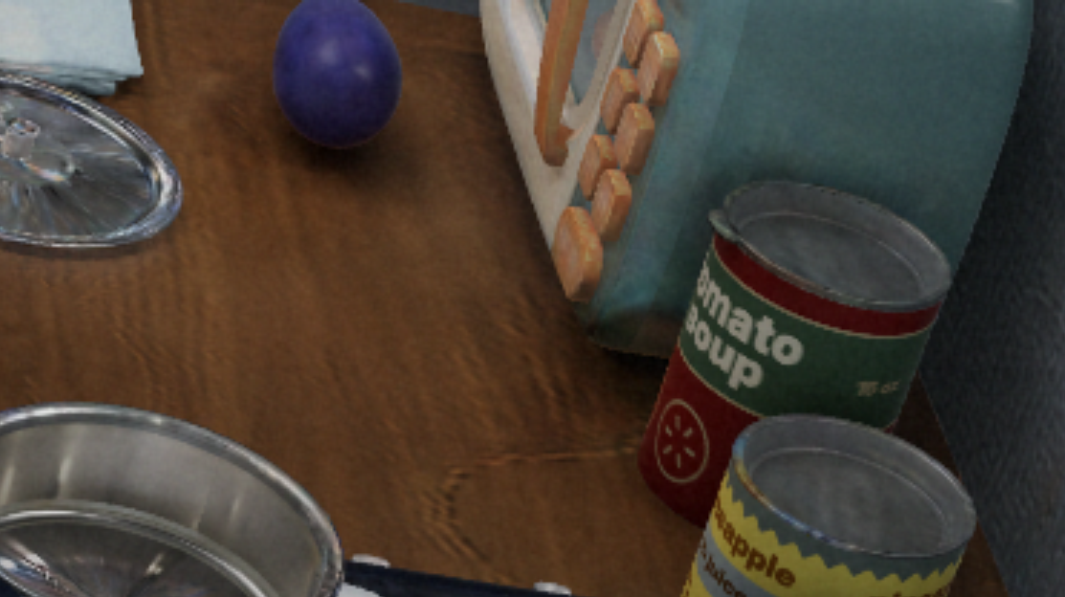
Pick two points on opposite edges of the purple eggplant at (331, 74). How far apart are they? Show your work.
Actual span ≈ 3.9 cm
Endpoints: (272, 74), (401, 74)
Span in pixels = 401 − 272 = 129 px
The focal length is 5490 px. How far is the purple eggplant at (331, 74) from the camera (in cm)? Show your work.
Distance from the camera = focal length × actual span ÷ span in pixels = 5490 × 3.9 ÷ 129 = 166.0 cm
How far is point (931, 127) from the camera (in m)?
1.546
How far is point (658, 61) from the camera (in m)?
1.531
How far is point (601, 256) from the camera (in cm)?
157.4
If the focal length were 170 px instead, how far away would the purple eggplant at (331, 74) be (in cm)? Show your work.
Distance from the camera = focal length × actual span ÷ span in pixels = 170 × 3.9 ÷ 129 = 5.1 cm
